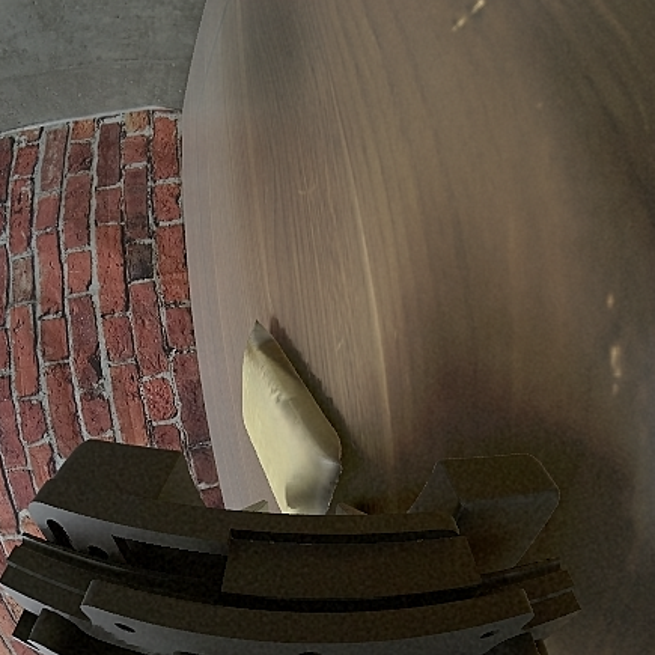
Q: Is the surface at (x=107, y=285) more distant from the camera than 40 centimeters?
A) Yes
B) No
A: A
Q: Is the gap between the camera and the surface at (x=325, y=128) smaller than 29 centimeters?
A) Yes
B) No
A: A
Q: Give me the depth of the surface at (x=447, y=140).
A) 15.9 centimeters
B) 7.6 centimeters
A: B
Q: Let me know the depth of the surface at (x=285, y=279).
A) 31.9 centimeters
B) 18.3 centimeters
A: B
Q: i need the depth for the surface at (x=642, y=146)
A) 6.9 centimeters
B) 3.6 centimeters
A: B
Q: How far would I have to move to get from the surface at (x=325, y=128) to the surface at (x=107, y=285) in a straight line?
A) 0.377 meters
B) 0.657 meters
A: B
